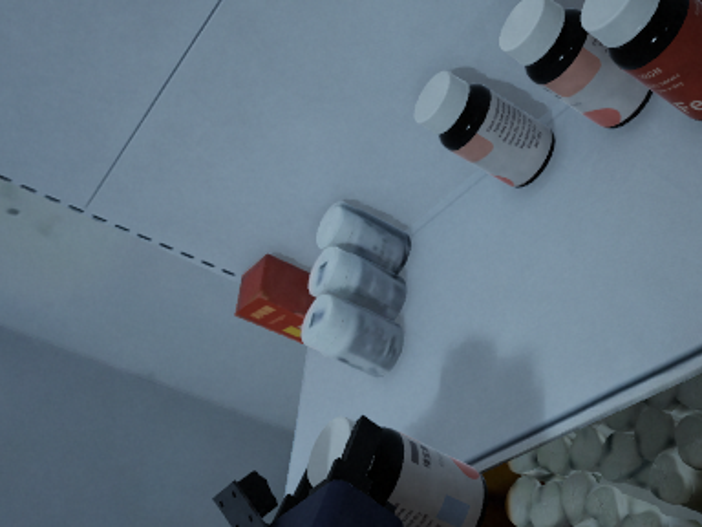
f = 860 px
- distance camera to the red label bottle at x=673, y=48 (metres): 0.509
- depth to the pink label bottle at x=494, y=129 (metres): 0.675
- estimated depth of the surface at x=401, y=269 (metres): 0.848
- camera range to the surface at x=684, y=401 (metres): 0.881
- the surface at x=450, y=463 depth estimate (metres): 0.551
